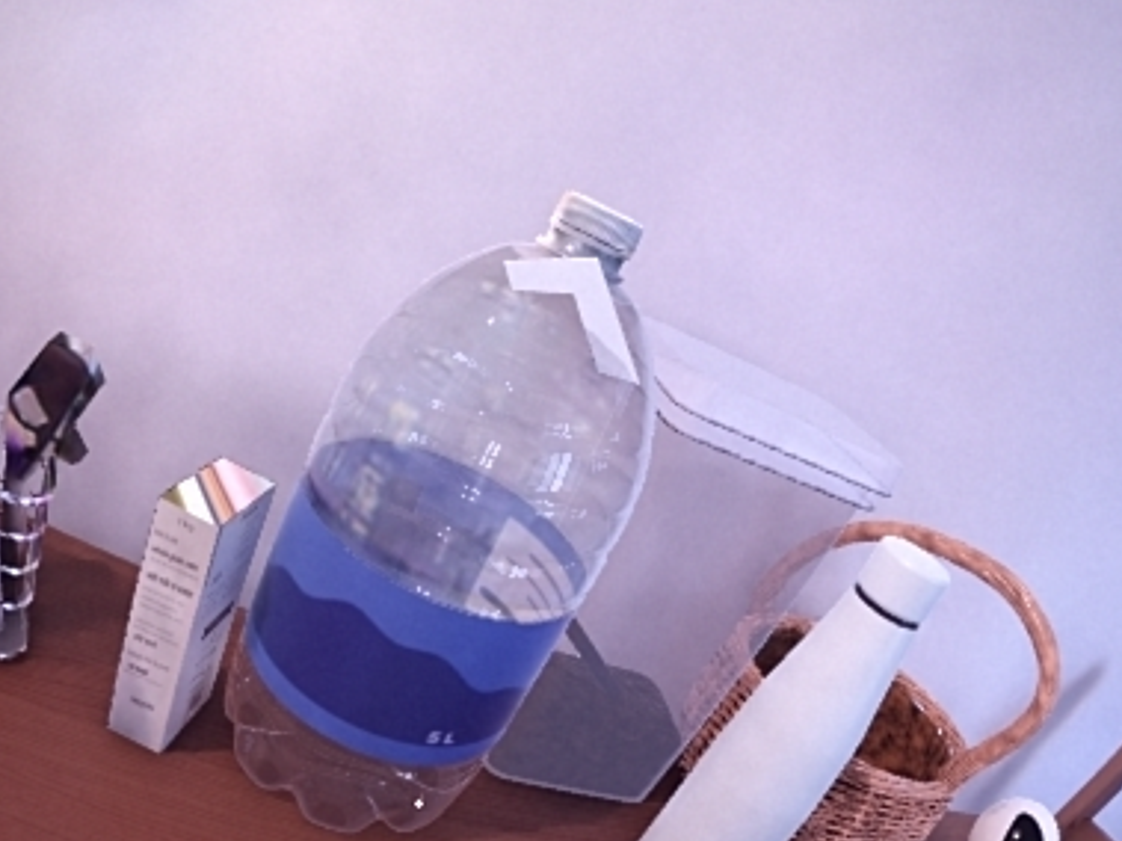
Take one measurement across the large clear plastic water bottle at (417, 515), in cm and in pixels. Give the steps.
Real size ≈ 13.9 cm
Edge pixels: (304, 459), (583, 598)
Size in the image = √((583 - 304)² + (598 - 459)²) = 312 px
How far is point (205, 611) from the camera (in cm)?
37.7
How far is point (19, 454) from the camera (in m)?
0.379
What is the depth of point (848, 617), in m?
0.409
